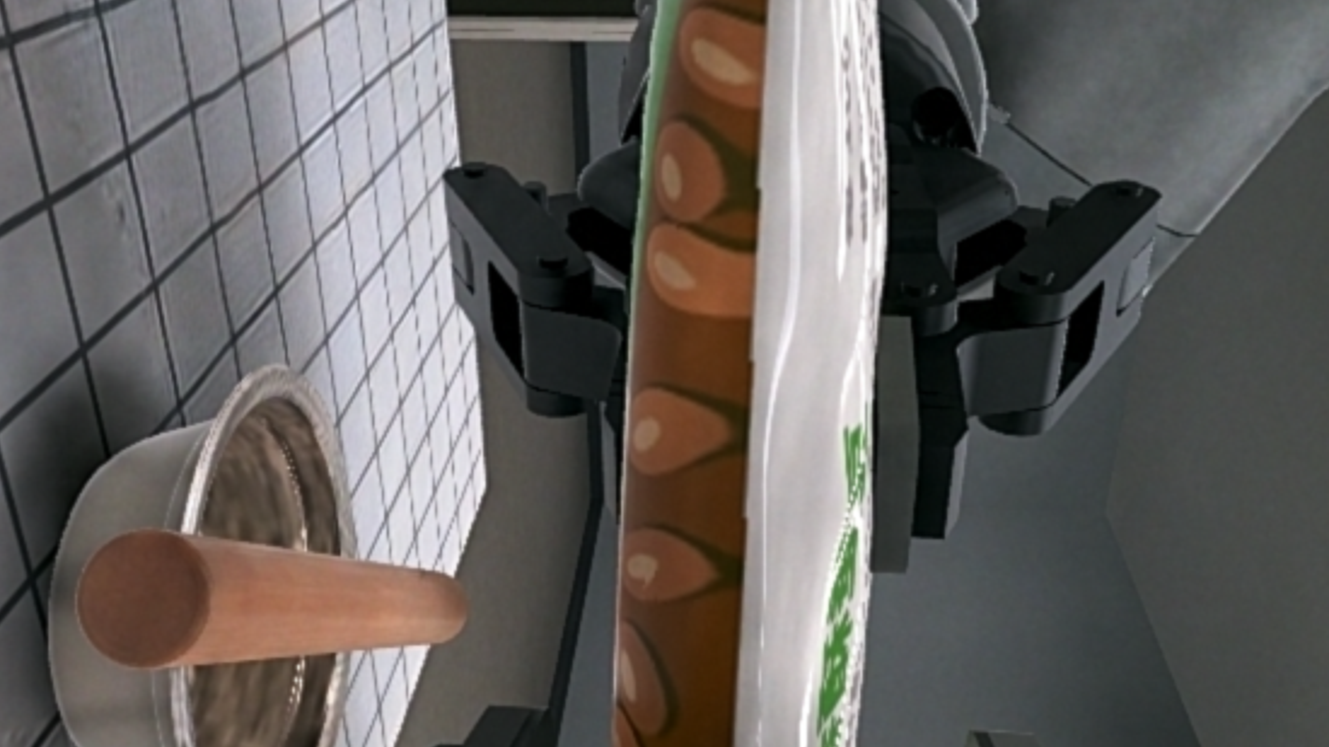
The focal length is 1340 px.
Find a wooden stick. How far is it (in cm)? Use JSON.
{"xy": [167, 571], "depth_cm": 24.9}
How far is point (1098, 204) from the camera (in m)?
0.233
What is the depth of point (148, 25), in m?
0.379
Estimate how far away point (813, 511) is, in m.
0.133
